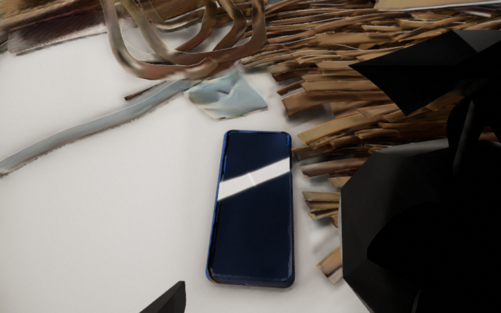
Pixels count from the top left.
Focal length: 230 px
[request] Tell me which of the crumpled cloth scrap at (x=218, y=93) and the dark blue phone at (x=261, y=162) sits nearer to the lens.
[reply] The dark blue phone.
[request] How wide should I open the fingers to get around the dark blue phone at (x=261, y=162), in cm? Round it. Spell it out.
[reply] Eight centimetres.
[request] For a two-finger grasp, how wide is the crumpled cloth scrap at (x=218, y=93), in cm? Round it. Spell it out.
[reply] Nine centimetres.
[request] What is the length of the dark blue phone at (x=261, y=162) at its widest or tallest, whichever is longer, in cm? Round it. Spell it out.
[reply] Sixteen centimetres.
